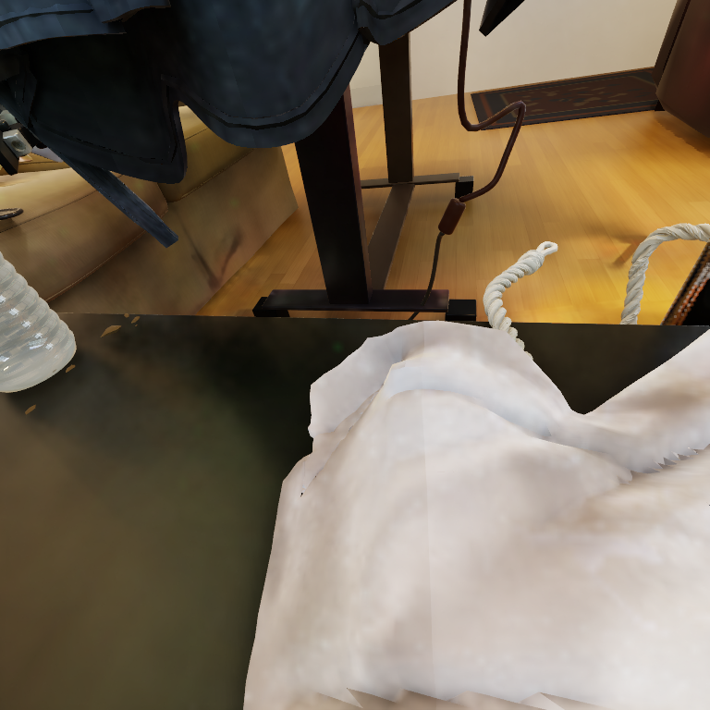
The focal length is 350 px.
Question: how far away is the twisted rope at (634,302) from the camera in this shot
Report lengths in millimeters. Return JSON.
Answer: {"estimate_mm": 267}

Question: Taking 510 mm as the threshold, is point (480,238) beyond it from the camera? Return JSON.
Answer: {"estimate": true}

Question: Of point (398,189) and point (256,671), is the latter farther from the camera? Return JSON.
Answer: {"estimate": false}

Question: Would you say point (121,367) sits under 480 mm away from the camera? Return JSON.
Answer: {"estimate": true}

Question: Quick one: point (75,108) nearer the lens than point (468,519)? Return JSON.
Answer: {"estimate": false}

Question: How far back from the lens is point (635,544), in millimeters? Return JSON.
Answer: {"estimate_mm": 75}

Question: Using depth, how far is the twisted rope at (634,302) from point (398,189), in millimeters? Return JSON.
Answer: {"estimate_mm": 1282}

